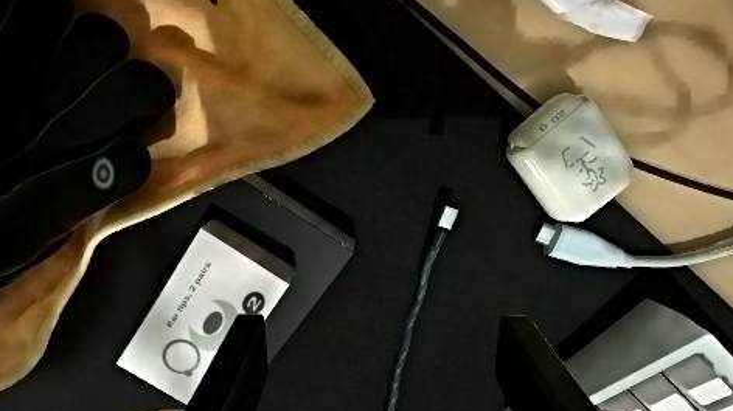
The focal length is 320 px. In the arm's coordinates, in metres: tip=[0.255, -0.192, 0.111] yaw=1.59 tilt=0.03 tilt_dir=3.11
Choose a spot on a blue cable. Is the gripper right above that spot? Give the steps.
Blue cable: at (444, 214)
Spot straight below the gripper: (370, 227)
Gap right in the image ≈ 0.038 m
Gap up in the image ≈ 0.012 m
Image right, in the arm's axes = (cos(yaw), sin(yaw)) = (cos(1.59), sin(1.59)) = (-0.019, 1.000)
Image up, in the arm's axes = (-sin(yaw), cos(yaw)) = (-1.000, -0.019)
Move = gap right × image right + gap up × image up = 0.038 × (-0.019, 1.000) + 0.012 × (-1.000, -0.019) = (-0.013, 0.038) m
Target = tip + move = (0.255, -0.192) + (-0.013, 0.038) = (0.242, -0.154) m
Length of the move = √((-0.013)² + 0.038²) = 0.040 m
Lined up (within 0.02 m)? 0.040 ≥ 0.02, so no
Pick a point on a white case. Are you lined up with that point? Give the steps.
White case: at (575, 137)
Spot straight below the gripper: (370, 227)
Gap right in the image ≈ 0.096 m
Gap up in the image ≈ 0.053 m
Image right, in the arm's axes = (cos(yaw), sin(yaw)) = (cos(1.59), sin(1.59)) = (-0.019, 1.000)
Image up, in the arm's axes = (-sin(yaw), cos(yaw)) = (-1.000, -0.019)
Move = gap right × image right + gap up × image up = 0.096 × (-0.019, 1.000) + 0.053 × (-1.000, -0.019) = (-0.055, 0.095) m
Target = tip + move = (0.255, -0.192) + (-0.055, 0.095) = (0.200, -0.097) m
Length of the move = √((-0.055)² + 0.095²) = 0.110 m
Lined up (within 0.02 m)? 0.110 ≥ 0.02, so no
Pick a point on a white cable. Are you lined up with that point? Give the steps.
White cable: at (566, 239)
Spot straight below the gripper: (370, 227)
Gap right in the image ≈ 0.107 m
Gap up in the image ≈ -0.004 m
Image right, in the arm's axes = (cos(yaw), sin(yaw)) = (cos(1.59), sin(1.59)) = (-0.019, 1.000)
Image up, in the arm's axes = (-sin(yaw), cos(yaw)) = (-1.000, -0.019)
Move = gap right × image right + gap up × image up = 0.107 × (-0.019, 1.000) + (-0.004) × (-1.000, -0.019) = (0.002, 0.107) m
Target = tip + move = (0.255, -0.192) + (0.002, 0.107) = (0.257, -0.085) m
Length of the move = √(0.002² + 0.107²) = 0.107 m
Lined up (within 0.02 m)? 0.107 ≥ 0.02, so no
